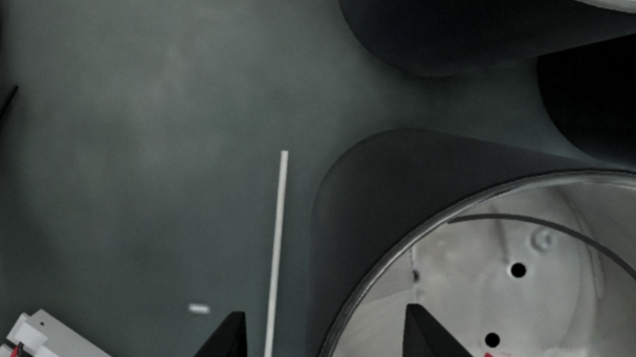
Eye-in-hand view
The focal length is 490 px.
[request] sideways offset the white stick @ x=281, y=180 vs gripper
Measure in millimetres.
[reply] Left: 18 mm.
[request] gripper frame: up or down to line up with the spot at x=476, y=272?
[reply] Down.
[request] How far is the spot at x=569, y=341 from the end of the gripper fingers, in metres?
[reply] 0.104 m.
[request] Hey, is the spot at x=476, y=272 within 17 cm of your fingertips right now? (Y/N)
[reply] Y.
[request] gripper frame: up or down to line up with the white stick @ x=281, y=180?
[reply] Down.
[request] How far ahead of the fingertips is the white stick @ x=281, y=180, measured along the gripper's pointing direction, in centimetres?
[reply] 12.4 cm.
